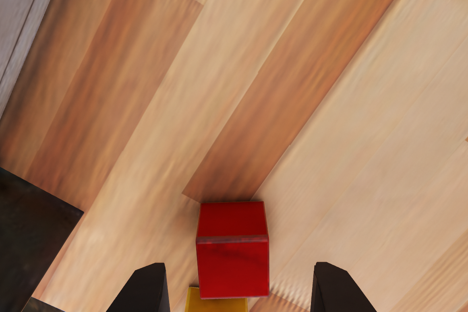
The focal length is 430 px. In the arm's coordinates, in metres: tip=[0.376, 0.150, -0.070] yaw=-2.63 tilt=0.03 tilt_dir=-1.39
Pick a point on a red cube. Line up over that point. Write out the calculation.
Red cube: at (223, 228)
Where the gripper would land: (240, 266)
Gap right in the image ≈ -0.007 m
Gap up in the image ≈ 0.013 m
Image right, in the arm's axes = (cos(yaw), sin(yaw)) = (cos(-2.63), sin(-2.63)) = (-0.872, -0.490)
Image up, in the arm's axes = (-sin(yaw), cos(yaw)) = (0.490, -0.872)
Move = gap right · image right + gap up · image up = -0.007 · (-0.872, -0.490) + 0.013 · (0.490, -0.872) = (0.012, -0.008) m
Goal = tip + move = (0.376, 0.150) + (0.012, -0.008) = (0.388, 0.142) m
Distance to move = √(0.012² + (-0.008)²) = 0.014 m
Already lined up (within 0.02 m)? 0.014 < 0.02, so yes
